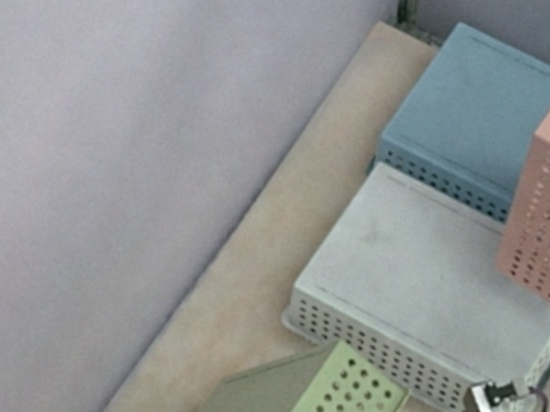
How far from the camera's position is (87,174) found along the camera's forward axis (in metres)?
1.914

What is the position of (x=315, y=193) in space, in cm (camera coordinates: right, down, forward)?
(4.7, -1.5, 241.0)

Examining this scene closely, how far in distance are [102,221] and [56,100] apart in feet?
0.866

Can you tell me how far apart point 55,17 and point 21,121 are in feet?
0.316

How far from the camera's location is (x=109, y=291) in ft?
6.974

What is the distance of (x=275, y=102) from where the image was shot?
233.3cm

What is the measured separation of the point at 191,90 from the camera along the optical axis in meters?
2.068

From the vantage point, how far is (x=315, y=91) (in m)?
2.452

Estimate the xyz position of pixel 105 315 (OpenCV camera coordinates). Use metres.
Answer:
(-0.176, 0.114, 2.148)

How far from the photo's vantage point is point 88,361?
2.168 meters

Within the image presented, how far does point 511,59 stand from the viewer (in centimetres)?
240.9

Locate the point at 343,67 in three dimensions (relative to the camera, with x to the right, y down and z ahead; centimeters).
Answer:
(8.2, -16.7, 250.2)

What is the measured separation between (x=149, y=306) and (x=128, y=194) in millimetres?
259

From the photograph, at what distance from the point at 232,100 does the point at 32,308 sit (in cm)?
37.4

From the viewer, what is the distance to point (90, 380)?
220.3 cm

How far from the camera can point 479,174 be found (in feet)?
7.625
